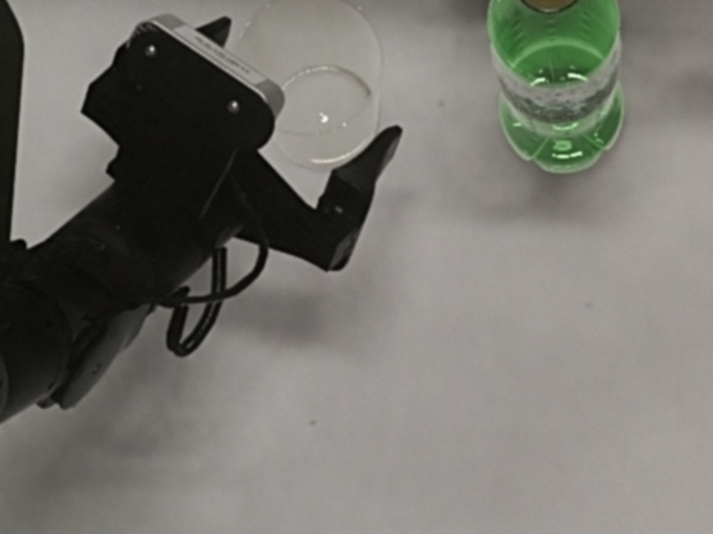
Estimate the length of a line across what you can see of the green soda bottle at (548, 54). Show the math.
Physical size ≈ 6.1 cm
Endpoints: (492, 57), (620, 51)
Apparent size = √((620 − 492)² + (57 − 51)²) = 128 px
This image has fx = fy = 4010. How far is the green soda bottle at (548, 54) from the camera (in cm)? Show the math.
Distance from the camera = focal length × physical size ÷ apparent size = 4010 × 6.1 ÷ 128 = 191.1 cm
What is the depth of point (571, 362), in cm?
200.2
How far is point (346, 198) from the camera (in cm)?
190.6
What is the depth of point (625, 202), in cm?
202.8
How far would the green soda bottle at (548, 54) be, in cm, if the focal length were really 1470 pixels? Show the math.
Distance from the camera = focal length × physical size ÷ apparent size = 1470 × 6.1 ÷ 128 = 70.1 cm
